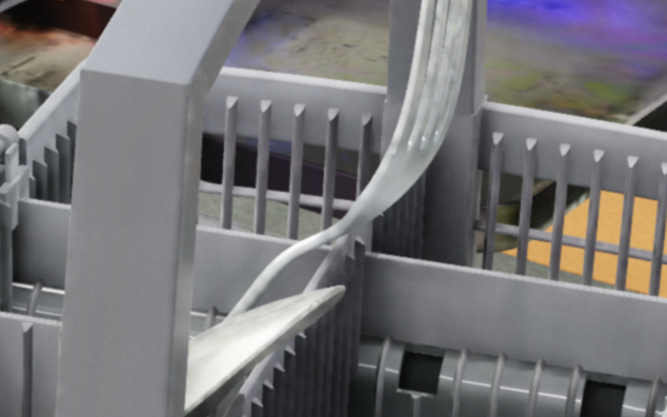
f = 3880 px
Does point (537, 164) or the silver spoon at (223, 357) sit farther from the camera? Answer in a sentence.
Between point (537, 164) and the silver spoon at (223, 357), the object deeper in the scene is point (537, 164).
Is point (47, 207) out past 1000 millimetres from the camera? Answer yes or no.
no
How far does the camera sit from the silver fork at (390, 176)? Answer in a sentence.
The camera sees the silver fork at (390, 176) at a depth of 709 millimetres.
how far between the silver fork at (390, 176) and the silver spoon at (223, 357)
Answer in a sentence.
Measured in 3D, the distance from the silver fork at (390, 176) to the silver spoon at (223, 357) is 91 millimetres.
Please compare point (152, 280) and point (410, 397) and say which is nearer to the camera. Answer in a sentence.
From the camera's viewpoint, the closer of point (152, 280) and point (410, 397) is point (152, 280).
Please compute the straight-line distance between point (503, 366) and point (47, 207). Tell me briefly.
Straight-line distance, point (503, 366) to point (47, 207): 95 millimetres.
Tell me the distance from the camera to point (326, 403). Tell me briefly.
Point (326, 403) has a depth from the camera of 729 millimetres.
